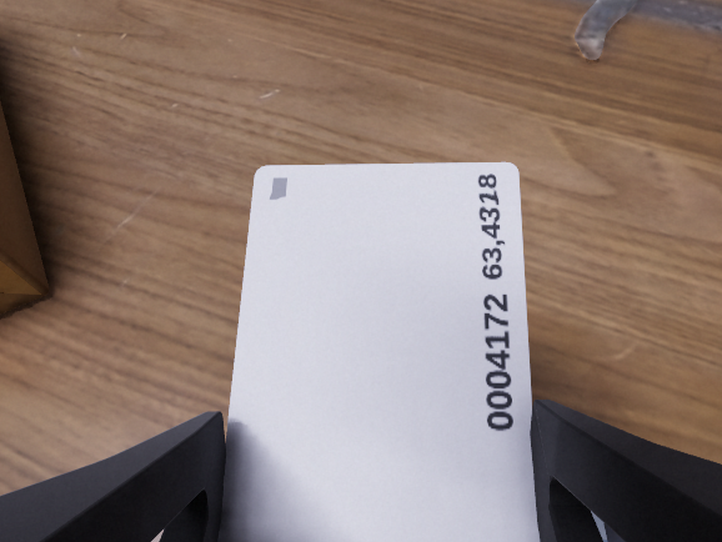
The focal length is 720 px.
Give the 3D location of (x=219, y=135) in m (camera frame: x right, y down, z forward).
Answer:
(-0.061, -0.058, 0.311)

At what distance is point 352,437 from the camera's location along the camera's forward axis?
126 mm

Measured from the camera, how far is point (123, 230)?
0.294m

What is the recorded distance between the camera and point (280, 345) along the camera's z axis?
0.134 meters

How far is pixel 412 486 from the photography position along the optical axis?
4.78 inches

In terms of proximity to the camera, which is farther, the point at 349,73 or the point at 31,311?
the point at 349,73

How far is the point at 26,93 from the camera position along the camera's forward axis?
0.333 m

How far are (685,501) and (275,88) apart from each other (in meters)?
0.281

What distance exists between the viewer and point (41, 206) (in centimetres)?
30.4

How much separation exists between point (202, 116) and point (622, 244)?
0.603 feet

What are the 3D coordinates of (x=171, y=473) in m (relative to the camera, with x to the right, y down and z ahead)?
(-0.025, 0.027, 0.095)

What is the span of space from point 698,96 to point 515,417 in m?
0.225

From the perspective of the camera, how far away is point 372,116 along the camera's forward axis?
0.306 meters

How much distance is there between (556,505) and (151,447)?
6.1cm

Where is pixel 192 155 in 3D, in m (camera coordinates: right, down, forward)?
(-0.072, -0.049, 0.307)

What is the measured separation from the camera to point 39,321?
280 mm

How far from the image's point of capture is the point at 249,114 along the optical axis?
314 mm

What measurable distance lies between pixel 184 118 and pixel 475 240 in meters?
0.213

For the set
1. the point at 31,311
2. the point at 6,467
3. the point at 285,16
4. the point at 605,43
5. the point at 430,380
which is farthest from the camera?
the point at 285,16

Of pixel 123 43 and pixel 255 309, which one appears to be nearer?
pixel 255 309

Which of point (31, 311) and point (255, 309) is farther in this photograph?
point (31, 311)

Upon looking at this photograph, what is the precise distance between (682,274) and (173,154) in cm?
21.0

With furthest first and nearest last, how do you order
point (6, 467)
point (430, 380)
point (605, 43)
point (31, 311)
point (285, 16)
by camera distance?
point (285, 16), point (605, 43), point (31, 311), point (6, 467), point (430, 380)
